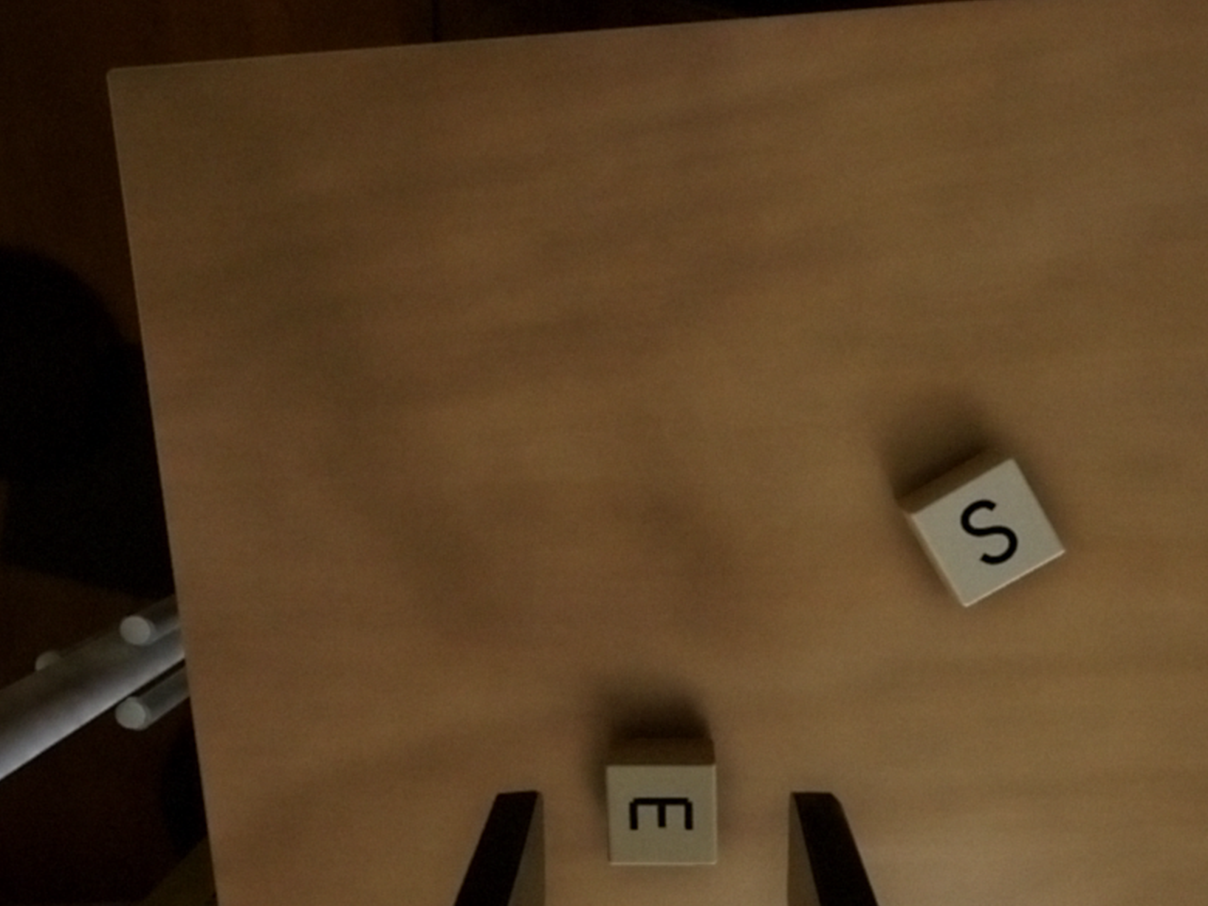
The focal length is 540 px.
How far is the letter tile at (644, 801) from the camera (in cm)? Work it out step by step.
True size ≈ 1.9 cm
Edges: (605, 801), (717, 801)
Size in pixels = 717 − 605 = 112 px
Distance from the camera = focal length × true size / size in pixels = 540 × 1.9 / 112 = 9.2 cm
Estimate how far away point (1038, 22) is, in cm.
8.9
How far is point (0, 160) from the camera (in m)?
0.832
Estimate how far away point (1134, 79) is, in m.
0.089
